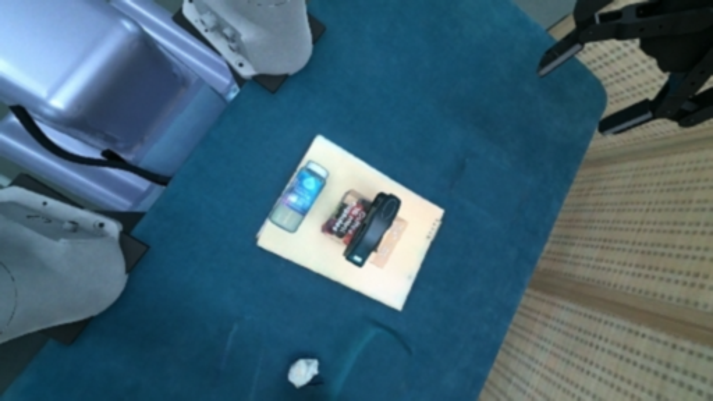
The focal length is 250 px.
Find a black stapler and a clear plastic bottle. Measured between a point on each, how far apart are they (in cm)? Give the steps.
Black stapler: pixel (386, 205), depth ≈ 36.1 cm
Clear plastic bottle: pixel (295, 209), depth ≈ 40.0 cm
Gap in the image plane ≈ 14.0 cm
Depth gap = 40.0 − 36.1 = 3.9 cm
Total distance = √(gap in the image plane² + depth gap²) = √(14.0² + 3.9²) = 14.5 cm
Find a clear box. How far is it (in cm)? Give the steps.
Location: (340, 217)
Edge pixels: (332, 239), (359, 193)
Span in the image = √((359 − 332)² + (239 − 193)²) = 53 px
Real span ≈ 8.5 cm
Distance = focal length × real span ÷ span in the image = 250 × 8.5 ÷ 53 = 40.1 cm
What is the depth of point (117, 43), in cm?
39.3
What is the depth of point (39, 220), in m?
0.342
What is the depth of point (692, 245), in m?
0.556
